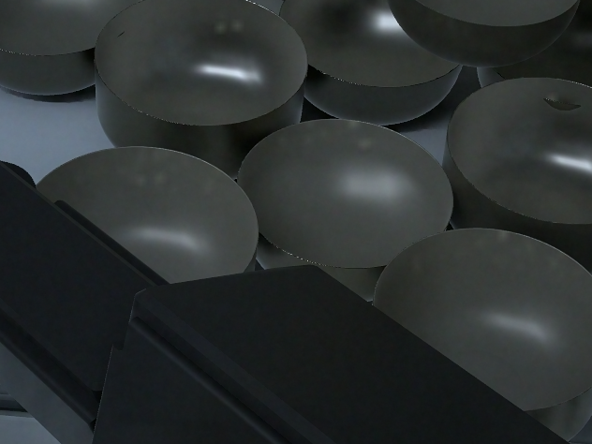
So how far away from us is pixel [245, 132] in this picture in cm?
95.6 cm
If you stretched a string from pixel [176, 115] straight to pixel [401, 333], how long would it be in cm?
52.0 cm
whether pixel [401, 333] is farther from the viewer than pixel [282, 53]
nope
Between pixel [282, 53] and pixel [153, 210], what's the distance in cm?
15.0 cm
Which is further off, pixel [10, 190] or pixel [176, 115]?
pixel [176, 115]
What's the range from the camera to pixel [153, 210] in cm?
94.8 cm
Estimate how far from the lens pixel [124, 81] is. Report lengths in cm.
103.1 cm
